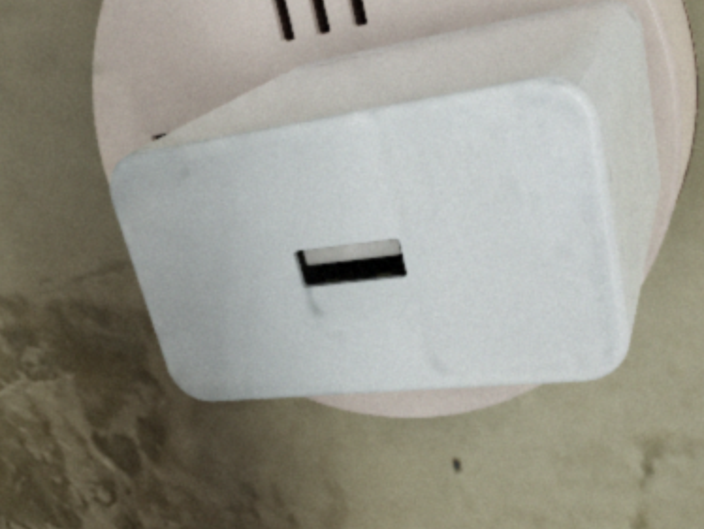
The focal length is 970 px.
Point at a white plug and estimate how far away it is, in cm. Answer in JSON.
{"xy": [430, 275], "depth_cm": 9.9}
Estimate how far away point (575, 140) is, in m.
0.09
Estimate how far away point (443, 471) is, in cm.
21.4
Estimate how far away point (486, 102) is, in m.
0.09
